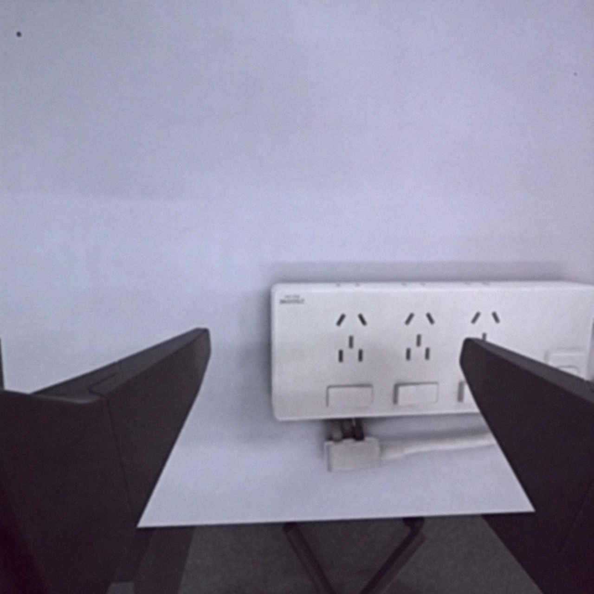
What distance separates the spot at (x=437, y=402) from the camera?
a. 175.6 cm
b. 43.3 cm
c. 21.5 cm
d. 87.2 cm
c
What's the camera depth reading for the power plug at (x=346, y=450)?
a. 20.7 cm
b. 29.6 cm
a
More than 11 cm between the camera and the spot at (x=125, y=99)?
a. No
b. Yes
b
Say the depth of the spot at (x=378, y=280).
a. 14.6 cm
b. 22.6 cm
b
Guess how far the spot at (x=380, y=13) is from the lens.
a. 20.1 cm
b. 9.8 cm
a
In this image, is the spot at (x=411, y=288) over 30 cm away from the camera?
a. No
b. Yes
a
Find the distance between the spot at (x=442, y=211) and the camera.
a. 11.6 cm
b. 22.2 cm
b
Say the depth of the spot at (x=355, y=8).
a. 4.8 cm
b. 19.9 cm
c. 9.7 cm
b
